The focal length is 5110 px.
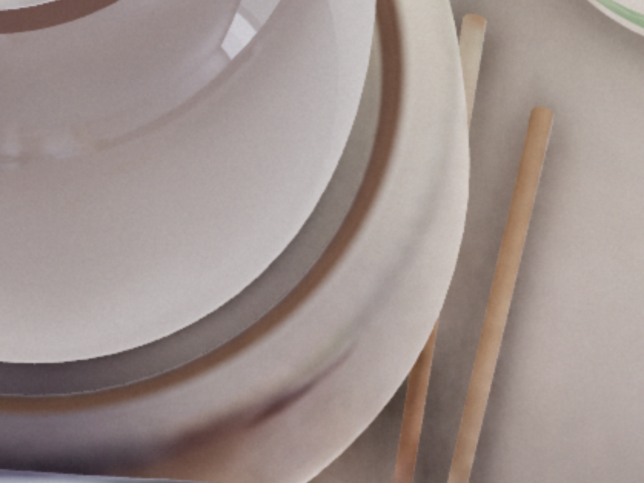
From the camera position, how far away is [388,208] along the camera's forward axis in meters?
1.037

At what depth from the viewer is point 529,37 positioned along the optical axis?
3.780ft

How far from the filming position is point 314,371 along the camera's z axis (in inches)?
40.59

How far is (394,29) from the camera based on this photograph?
1.053m

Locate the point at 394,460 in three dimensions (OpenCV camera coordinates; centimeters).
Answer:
(1.6, 4.8, 111.7)

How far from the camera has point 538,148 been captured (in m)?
1.135

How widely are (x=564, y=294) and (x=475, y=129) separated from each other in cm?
4.4

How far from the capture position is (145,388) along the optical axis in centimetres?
102.6

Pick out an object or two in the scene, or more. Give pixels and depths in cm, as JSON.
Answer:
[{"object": "chopstick", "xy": [480, 400], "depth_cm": 110.8}]

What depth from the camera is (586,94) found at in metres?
1.147

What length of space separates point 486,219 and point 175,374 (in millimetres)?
132

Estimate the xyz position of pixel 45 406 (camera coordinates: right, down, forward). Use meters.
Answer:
(-0.055, 0.033, 1.025)

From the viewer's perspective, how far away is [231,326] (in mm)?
1037
